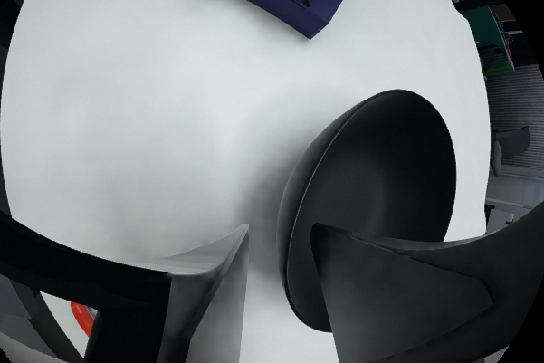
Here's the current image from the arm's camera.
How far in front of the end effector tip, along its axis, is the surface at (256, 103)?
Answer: 8.1 centimeters
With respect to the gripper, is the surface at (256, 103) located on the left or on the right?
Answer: left
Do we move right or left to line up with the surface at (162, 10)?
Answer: left
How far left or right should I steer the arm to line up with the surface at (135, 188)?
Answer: left by 9.7 centimeters
